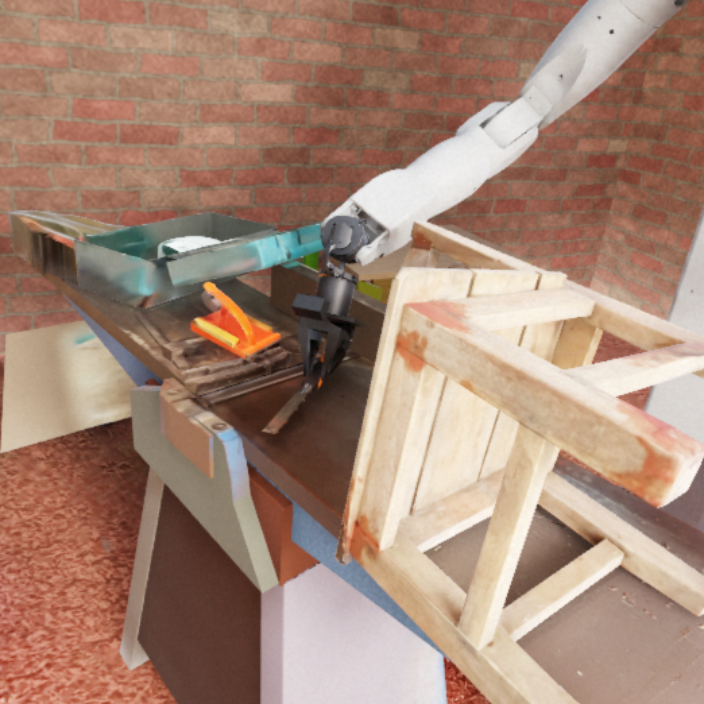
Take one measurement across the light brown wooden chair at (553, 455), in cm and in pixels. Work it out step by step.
Actual size: about 37.6 cm
Endpoints: (460, 669), (621, 302)
Size in pixels = sqrt((621 - 460)^2 + (669 - 302)^2) = 401 px
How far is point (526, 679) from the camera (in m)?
0.468
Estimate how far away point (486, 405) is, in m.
0.653
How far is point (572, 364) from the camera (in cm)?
67.8
